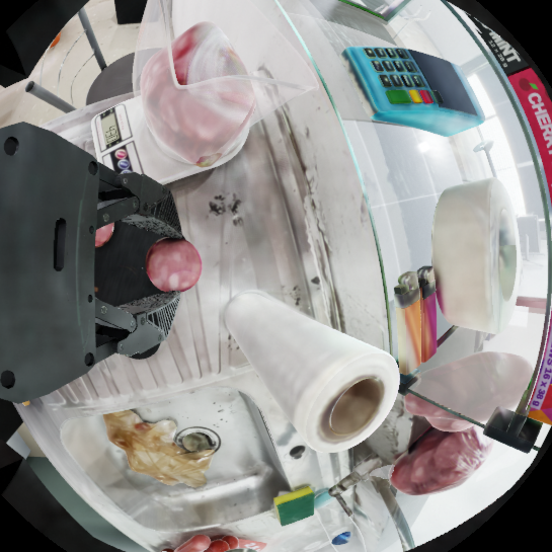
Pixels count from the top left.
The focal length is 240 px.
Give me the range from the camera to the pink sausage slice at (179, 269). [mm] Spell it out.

one hundred ninety millimetres

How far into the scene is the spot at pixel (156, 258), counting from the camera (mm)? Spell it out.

one hundred seventy-nine millimetres

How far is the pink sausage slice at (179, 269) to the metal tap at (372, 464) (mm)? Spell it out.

three hundred eighty-five millimetres

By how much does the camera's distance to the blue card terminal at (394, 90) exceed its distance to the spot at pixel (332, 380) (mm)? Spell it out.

thirty-two millimetres

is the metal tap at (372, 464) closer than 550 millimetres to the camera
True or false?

true

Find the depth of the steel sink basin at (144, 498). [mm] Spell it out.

three hundred eighteen millimetres

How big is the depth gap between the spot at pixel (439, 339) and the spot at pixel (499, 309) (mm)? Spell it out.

fifty millimetres

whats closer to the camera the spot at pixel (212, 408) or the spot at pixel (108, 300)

the spot at pixel (108, 300)

